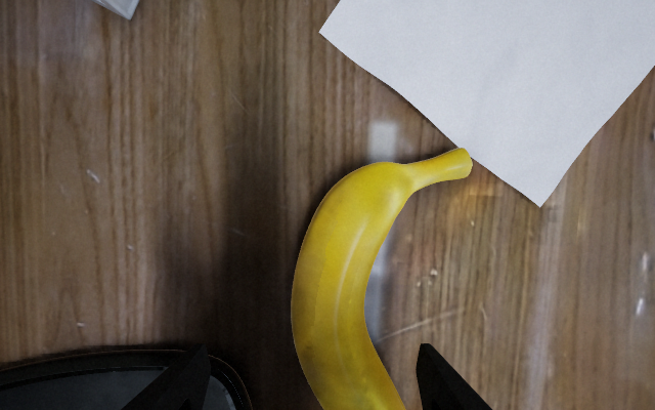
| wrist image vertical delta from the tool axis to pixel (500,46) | 10 cm up |
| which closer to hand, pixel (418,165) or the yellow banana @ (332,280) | the yellow banana @ (332,280) |
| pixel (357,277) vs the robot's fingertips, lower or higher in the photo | higher |
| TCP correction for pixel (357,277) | 2 cm to the right, then 1 cm up |
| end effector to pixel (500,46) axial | 10 cm |
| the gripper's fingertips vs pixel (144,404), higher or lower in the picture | higher |
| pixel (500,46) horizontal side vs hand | right |
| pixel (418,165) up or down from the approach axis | up |
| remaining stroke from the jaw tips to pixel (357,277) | 3 cm |
